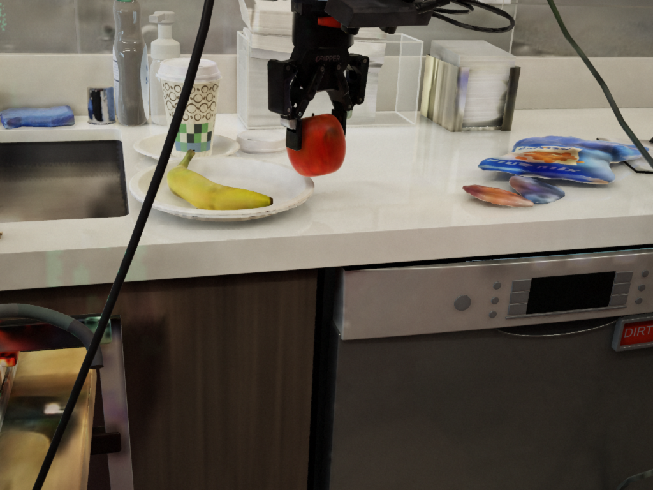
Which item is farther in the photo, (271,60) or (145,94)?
(145,94)

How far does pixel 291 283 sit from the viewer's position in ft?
2.853

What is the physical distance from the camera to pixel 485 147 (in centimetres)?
122.7

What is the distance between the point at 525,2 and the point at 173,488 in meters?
1.088

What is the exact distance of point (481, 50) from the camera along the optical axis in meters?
1.327

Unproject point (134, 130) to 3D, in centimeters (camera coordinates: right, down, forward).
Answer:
(-31.1, -18.5, 122.0)

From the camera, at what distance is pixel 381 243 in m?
0.870

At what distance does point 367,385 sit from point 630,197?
44.0 centimetres

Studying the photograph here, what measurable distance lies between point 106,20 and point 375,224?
0.673 metres

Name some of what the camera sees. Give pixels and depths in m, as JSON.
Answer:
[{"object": "red apple", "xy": [326, 159], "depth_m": 0.893}, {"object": "dish soap bottle", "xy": [132, 60], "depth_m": 1.200}, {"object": "blue snack packet", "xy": [595, 168], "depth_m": 1.063}, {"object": "metal holder", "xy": [447, 81], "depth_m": 1.311}, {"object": "banana", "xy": [203, 194], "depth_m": 0.865}]

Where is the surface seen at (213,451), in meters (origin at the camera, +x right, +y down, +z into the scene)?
(-0.139, 0.255, 0.931)

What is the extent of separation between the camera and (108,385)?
58.1 centimetres

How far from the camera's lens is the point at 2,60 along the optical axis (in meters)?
1.226

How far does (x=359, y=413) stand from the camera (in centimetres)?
96.0

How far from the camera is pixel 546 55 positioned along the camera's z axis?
150.6cm

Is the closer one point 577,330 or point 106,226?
point 106,226

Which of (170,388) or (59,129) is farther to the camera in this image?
(59,129)

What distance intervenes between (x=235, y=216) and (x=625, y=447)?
700mm
